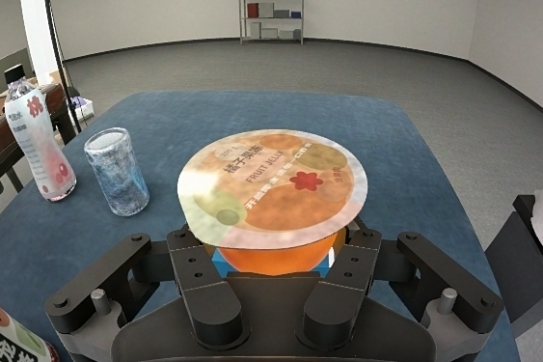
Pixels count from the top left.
Prompt: How far should you strafe to line up with the pink drink bottle at 55,170 (cm)? Digits only. Positive means right.
Response: -31.0

Prompt: How far am I from the cylindrical container at 122,199, measured at the fingertips (cm)? Digits only.
Response: 22.0

Prompt: How far forward, along the gripper's axis, is the pink drink bottle at 55,170 from the tips of the jaws (cm)? Digits only.
Response: 14.2

